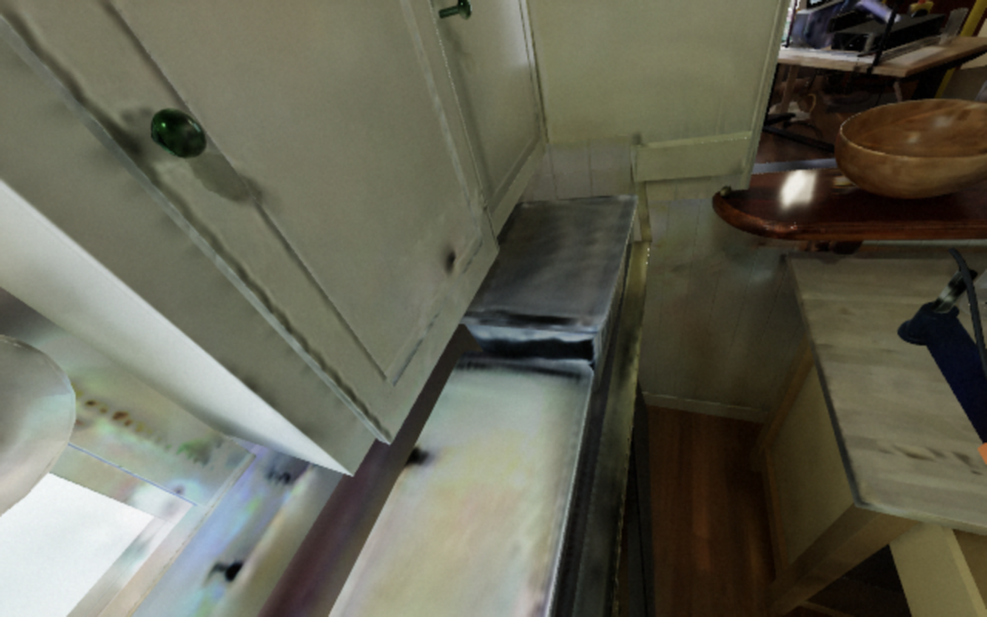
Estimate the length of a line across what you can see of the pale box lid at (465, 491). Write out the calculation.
True size ≈ 29.2 cm
Edge pixels: (398, 479), (569, 511)
Apparent size = √((569 − 398)² + (511 − 479)²) = 174 px
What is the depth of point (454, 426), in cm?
68.9
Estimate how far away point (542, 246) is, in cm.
82.2
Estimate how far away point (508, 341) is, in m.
0.755
